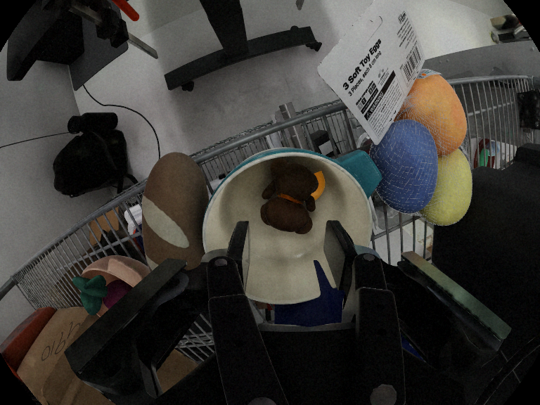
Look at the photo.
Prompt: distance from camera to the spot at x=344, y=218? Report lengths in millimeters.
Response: 193mm

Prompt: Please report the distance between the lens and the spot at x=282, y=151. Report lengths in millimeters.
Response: 127mm

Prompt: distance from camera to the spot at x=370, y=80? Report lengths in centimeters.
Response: 10.3cm

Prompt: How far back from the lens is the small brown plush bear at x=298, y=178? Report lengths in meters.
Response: 0.159m

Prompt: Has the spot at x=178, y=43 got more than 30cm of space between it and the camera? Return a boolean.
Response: true

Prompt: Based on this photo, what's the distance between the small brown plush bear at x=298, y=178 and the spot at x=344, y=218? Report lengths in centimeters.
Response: 6.8cm

